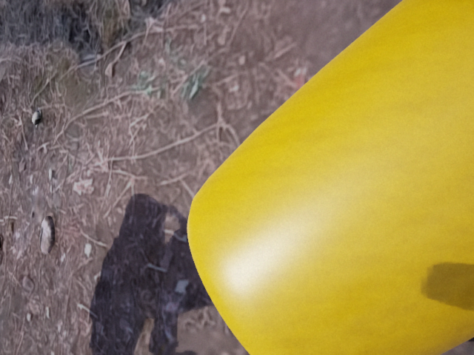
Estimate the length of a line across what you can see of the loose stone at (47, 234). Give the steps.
Physical size ≈ 4.9 cm
Edge pixels: (47, 215), (47, 253)
Size in pixels = 253 − 215 = 38 px
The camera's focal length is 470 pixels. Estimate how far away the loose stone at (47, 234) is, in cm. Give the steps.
Depth = focal length × physical size / size in pixels = 470 × 4.9 / 38 = 60.6 cm
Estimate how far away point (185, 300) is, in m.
0.428
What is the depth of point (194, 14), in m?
0.451
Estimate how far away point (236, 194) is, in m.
0.190
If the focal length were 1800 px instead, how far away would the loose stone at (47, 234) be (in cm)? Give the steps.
Depth = focal length × physical size / size in pixels = 1800 × 4.9 / 38 = 232.1 cm
